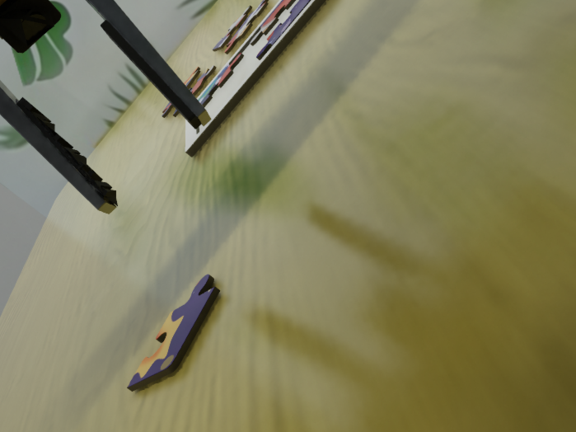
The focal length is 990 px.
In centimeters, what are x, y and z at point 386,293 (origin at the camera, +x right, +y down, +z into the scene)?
(2.0, 1.6, 20.3)

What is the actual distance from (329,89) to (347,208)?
11.3 cm

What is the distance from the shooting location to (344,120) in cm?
31.6

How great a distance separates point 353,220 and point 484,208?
0.060 metres

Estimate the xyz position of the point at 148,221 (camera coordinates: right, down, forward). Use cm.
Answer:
(-6.9, 0.3, 48.9)

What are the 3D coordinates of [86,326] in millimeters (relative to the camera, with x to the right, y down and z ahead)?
(-89, 49, 440)

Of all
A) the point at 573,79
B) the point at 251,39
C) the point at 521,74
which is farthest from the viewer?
the point at 251,39

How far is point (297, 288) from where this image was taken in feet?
0.814

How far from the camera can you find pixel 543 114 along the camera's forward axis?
0.198 meters

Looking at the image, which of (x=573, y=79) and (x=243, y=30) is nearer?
(x=573, y=79)

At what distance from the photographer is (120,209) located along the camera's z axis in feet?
1.954

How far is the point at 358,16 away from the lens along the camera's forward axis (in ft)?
1.326

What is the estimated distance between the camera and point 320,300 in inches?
9.06

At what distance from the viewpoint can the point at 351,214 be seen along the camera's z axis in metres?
0.252

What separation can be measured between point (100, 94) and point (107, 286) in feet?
1.986

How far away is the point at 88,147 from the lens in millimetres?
1057

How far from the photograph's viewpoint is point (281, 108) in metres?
0.408

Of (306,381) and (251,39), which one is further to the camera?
(251,39)

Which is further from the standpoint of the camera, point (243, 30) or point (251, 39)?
point (243, 30)

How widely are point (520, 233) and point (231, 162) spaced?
25.4 cm

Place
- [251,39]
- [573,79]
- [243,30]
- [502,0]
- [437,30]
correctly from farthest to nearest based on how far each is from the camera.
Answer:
[243,30] > [251,39] > [437,30] > [502,0] > [573,79]

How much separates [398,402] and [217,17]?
764mm
